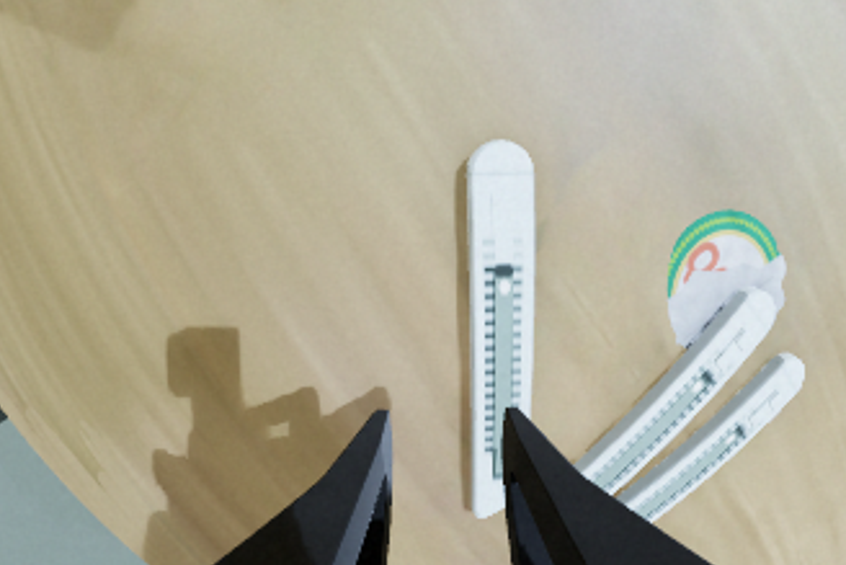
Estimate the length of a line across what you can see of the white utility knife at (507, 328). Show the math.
Physical span ~ 2.3 cm
Endpoints: (470, 328), (533, 328)
Span in pixels = 533 - 470 = 63 px
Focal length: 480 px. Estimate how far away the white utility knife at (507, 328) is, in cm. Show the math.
Depth = focal length * physical span / span in pixels = 480 * 2.3 / 63 = 17.5 cm
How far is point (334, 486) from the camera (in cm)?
6.9
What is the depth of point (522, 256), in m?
0.16
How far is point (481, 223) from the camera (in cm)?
15.9
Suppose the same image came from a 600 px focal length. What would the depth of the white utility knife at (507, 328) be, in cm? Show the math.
Depth = focal length * physical span / span in pixels = 600 * 2.3 / 63 = 21.9 cm
